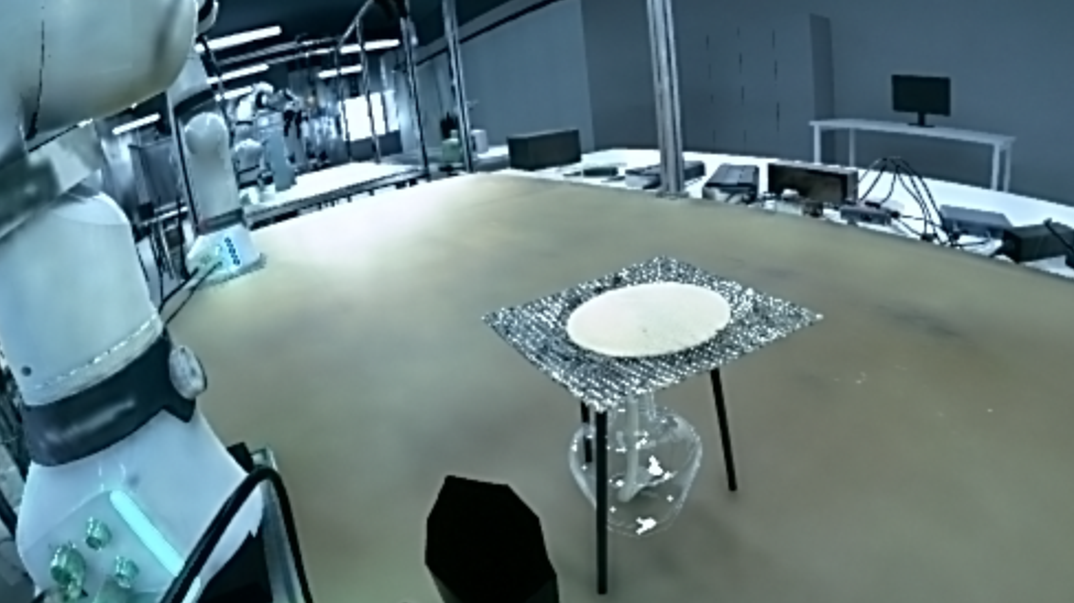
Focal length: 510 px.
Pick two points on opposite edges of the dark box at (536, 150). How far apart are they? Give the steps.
Physical size ≈ 30.7 cm
Opposite edges: (508, 155), (580, 144)
Size in pixels = √((580 - 508)² + (155 - 144)²) = 73 px
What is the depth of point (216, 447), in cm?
25.2
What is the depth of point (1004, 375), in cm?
36.3
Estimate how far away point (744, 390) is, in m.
0.409
